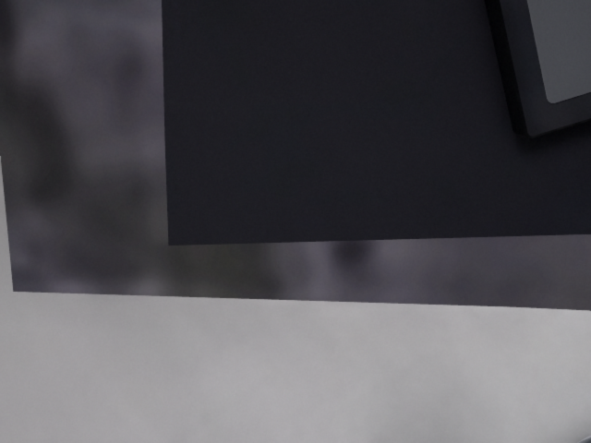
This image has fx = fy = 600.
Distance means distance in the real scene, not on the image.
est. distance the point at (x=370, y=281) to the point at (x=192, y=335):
0.051m
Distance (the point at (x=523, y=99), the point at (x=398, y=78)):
0.030m
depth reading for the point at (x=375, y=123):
0.151m
